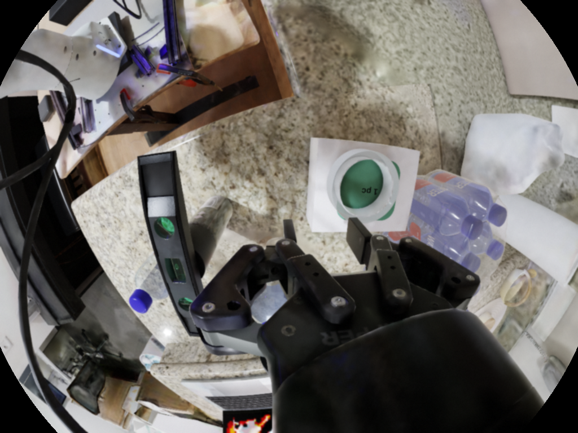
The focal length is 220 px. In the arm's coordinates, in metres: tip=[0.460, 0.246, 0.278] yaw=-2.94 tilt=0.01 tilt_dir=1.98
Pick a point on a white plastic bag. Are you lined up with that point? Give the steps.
White plastic bag: pixel (493, 145)
Where the gripper would land: (296, 177)
Offset right in the image ≈ 0.318 m
Offset up in the image ≈ 0.093 m
Image right, in the arm's axes = (cos(yaw), sin(yaw)) = (cos(-2.94), sin(-2.94)) = (-0.980, -0.200)
Image up, in the arm's axes = (-sin(yaw), cos(yaw)) = (0.200, -0.980)
Move = offset right × image right + offset up × image up = 0.318 × (-0.980, -0.200) + 0.093 × (0.200, -0.980) = (-0.293, -0.155) m
Goal = tip + move = (0.460, 0.246) + (-0.293, -0.155) = (0.167, 0.091) m
Length of the move = √((-0.293)² + (-0.155)²) = 0.331 m
Lined up (within 0.02 m)? 0.331 ≥ 0.02, so no
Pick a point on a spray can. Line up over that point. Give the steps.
Spray can: pixel (220, 211)
Where the gripper would land: (296, 177)
Offset right in the image ≈ -0.116 m
Offset up in the image ≈ -0.034 m
Image right, in the arm's axes = (cos(yaw), sin(yaw)) = (cos(-2.94), sin(-2.94)) = (-0.980, -0.200)
Image up, in the arm's axes = (-sin(yaw), cos(yaw)) = (0.200, -0.980)
Move = offset right × image right + offset up × image up = -0.116 × (-0.980, -0.200) + (-0.034) × (0.200, -0.980) = (0.107, 0.057) m
Goal = tip + move = (0.460, 0.246) + (0.107, 0.057) = (0.567, 0.303) m
Length of the move = √(0.107² + 0.057²) = 0.121 m
Lined up already (within 0.02 m)? 0.121 ≥ 0.02, so no
